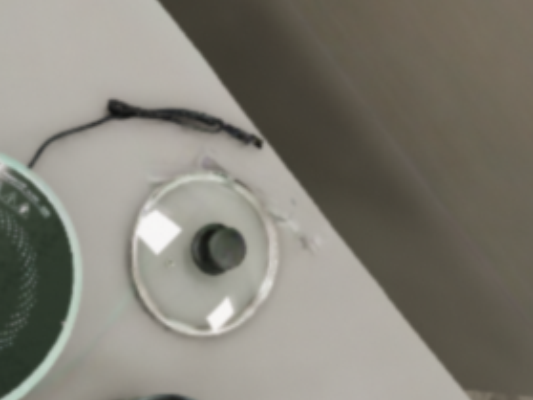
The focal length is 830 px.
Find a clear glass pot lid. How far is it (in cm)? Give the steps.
Position in the image: (205, 251)
Edges: (149, 308), (259, 197)
Span in the image = √((259 - 149)² + (308 - 197)²) = 156 px
Physical span ≈ 19.4 cm
Distance from the camera = focal length · physical span / span in the image = 830 · 19.4 / 156 = 103.2 cm
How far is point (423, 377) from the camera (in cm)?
115.4
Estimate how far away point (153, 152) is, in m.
0.991
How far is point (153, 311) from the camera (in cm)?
93.6
